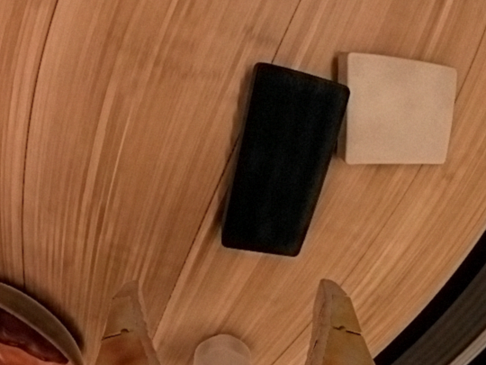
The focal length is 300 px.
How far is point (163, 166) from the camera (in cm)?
21.6
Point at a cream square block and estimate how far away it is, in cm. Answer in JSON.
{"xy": [405, 94], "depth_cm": 16.6}
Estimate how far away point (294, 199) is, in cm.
20.0
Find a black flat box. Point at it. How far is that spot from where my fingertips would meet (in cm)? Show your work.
Where the fingertips would meet: pixel (230, 288), depth ~ 15.4 cm
Black flat box: pixel (277, 196), depth ~ 19.9 cm
Forward = object depth - fingertip depth = 19.9 - 15.4 = 4.5 cm
Right of the fingertips ~ 3.3 cm
Down from the fingertips ~ -5.1 cm
Total distance = sqrt(forward**2 + right**2 + down**2) = sqrt(4.5**2 + 3.3**2 + (-5.1)**2) = 7.6 cm
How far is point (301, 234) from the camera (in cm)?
21.4
